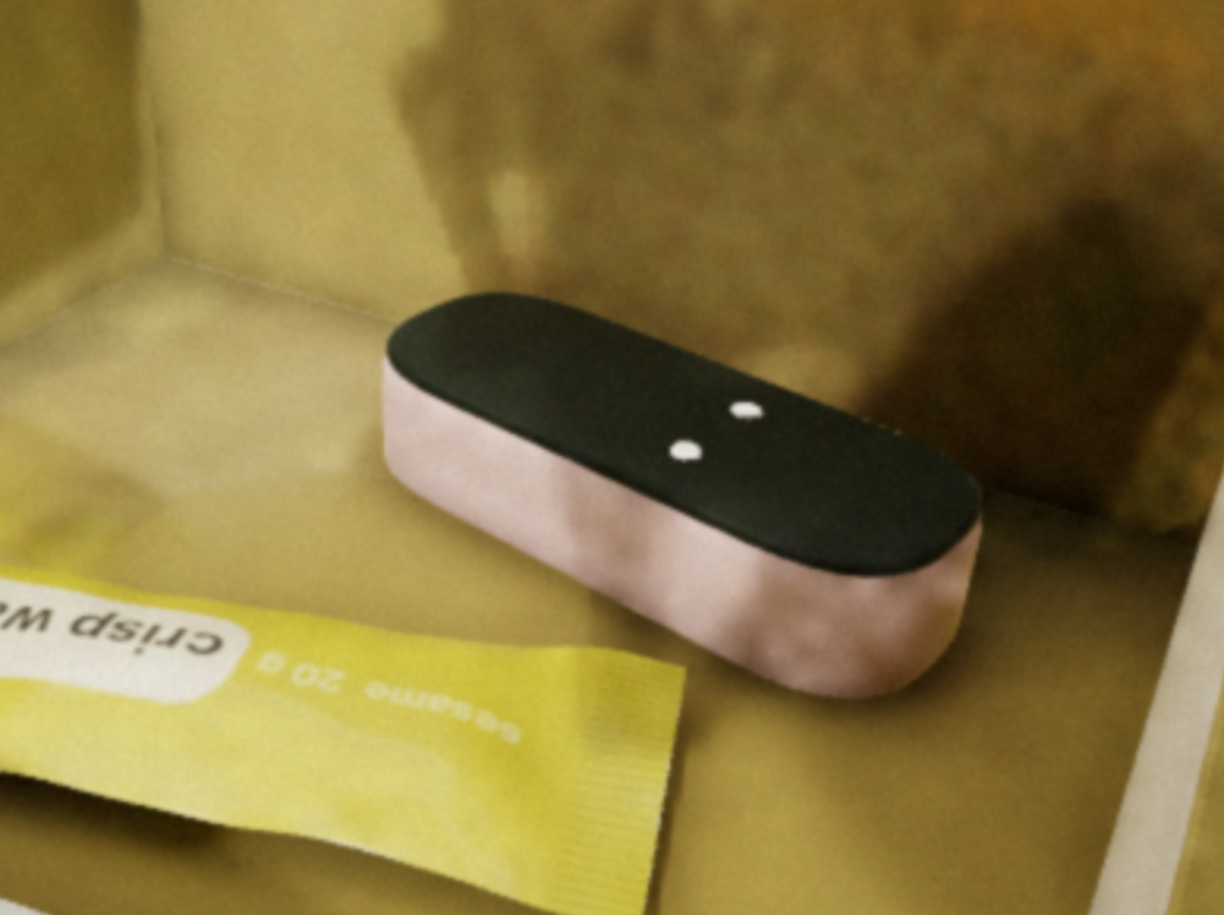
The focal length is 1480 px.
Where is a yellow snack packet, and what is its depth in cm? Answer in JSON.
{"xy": [117, 699], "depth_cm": 20.9}
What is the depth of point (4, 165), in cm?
32.0
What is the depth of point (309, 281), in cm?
35.2
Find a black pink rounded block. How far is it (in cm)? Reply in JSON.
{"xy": [523, 391], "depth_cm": 26.1}
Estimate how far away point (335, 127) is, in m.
0.33
